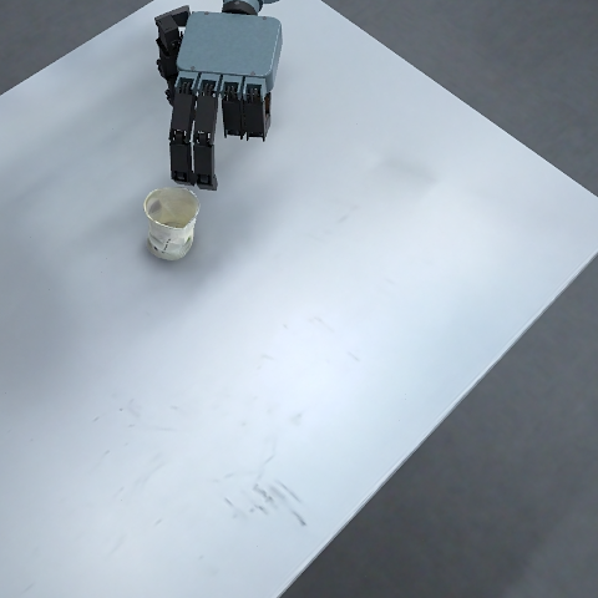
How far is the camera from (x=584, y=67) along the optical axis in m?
2.44

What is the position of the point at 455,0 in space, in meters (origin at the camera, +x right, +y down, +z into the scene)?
(0.447, -0.852, 2.530)

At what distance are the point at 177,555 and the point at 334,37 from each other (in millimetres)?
814

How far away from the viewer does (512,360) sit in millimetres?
1949

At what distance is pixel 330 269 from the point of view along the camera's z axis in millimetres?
1136

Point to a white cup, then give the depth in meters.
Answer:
(176,223), 1.143 meters

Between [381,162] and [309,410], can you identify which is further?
[381,162]

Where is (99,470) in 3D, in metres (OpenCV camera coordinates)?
(-0.223, 0.191, 0.971)

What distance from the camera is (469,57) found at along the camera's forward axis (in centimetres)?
241.7

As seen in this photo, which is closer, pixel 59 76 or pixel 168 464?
pixel 168 464

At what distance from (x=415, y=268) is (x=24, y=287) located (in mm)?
497

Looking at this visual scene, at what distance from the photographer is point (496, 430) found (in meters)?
1.86

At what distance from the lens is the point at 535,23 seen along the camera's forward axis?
2.51 meters

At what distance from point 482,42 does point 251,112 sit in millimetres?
1666

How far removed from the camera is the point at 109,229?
1.13m

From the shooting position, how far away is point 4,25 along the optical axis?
231.4 centimetres

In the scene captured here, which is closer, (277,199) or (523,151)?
(277,199)

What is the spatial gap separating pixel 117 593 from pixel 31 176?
0.56 meters
